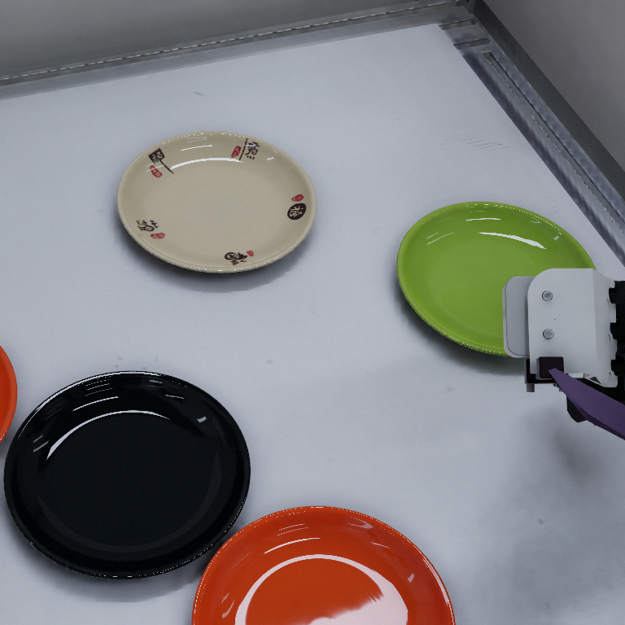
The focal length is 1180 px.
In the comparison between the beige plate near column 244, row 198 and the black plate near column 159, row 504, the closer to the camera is the black plate.
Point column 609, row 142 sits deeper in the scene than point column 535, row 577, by 11.1in.
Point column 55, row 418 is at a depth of 29.7in.
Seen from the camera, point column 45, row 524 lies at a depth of 27.9in.
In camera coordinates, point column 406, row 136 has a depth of 38.5in.
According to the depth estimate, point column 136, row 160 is 35.6in from the camera.
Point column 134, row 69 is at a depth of 40.2in.
